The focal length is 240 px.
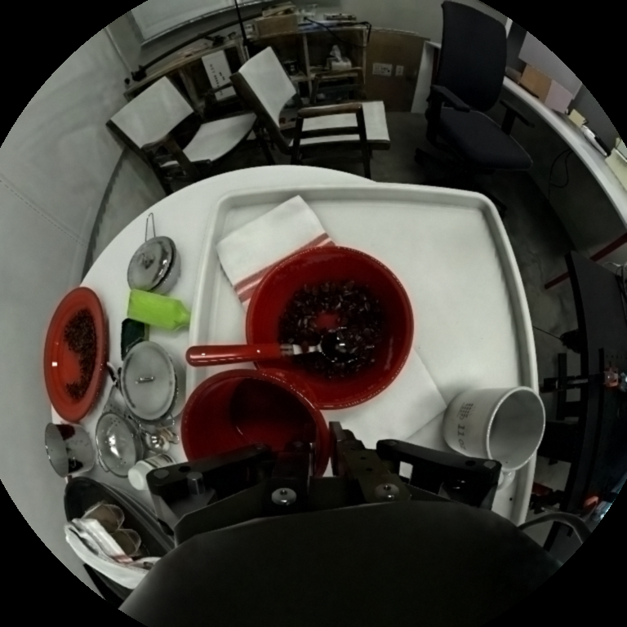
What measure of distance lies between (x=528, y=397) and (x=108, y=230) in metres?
1.264

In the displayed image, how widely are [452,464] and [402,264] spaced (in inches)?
10.66

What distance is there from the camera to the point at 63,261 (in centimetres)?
46.7

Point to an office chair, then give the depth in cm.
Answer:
(472, 143), 72.3 cm

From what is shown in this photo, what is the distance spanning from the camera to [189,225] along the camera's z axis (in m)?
0.355

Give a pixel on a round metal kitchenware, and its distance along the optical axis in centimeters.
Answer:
(154, 254), 30.4 centimeters

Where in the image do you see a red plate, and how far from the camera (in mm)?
(68, 409), 258 mm

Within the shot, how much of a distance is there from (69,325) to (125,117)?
3.612ft

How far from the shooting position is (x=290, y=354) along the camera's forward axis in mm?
228

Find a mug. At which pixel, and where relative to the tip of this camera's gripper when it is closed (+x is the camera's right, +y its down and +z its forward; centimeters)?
(512, 437), offset (21.3, 5.7, 3.5)

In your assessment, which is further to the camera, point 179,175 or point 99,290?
point 179,175

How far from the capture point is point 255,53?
0.764 meters

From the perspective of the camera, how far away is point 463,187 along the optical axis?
0.890 metres

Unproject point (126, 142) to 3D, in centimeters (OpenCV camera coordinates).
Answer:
(-89.7, -82.3, 72.1)

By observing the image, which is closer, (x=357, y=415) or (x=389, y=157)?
(x=357, y=415)

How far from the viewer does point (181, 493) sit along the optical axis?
5.7cm

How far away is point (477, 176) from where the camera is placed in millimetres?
1247

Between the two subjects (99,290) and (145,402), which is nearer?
(145,402)

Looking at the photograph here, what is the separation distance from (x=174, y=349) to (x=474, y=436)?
1.205ft

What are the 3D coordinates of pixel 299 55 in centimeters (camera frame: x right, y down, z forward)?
(-8.9, -161.0, 91.2)

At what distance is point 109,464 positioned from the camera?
21.8 cm
